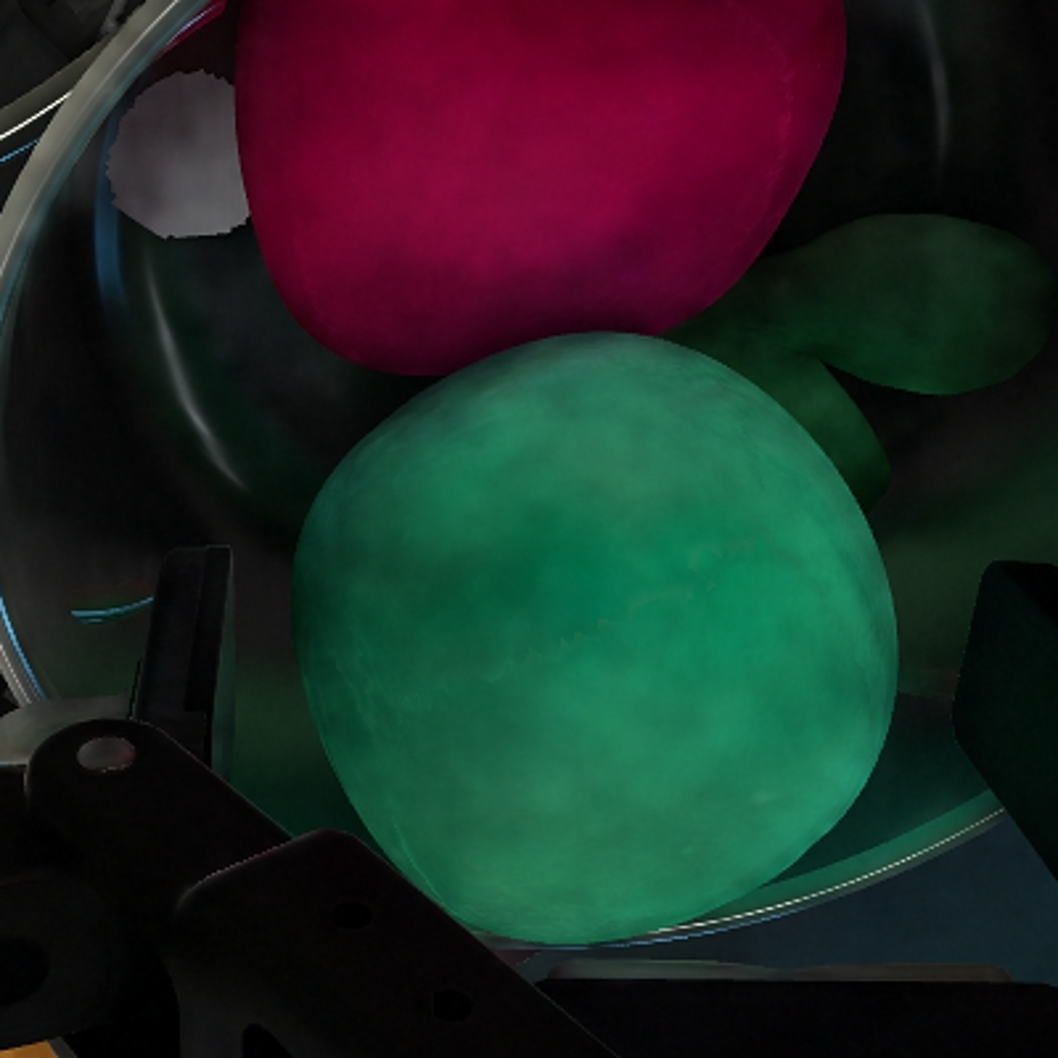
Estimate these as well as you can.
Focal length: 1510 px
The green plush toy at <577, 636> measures 5.7 centimeters across.
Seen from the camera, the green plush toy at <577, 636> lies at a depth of 13.3 centimeters.
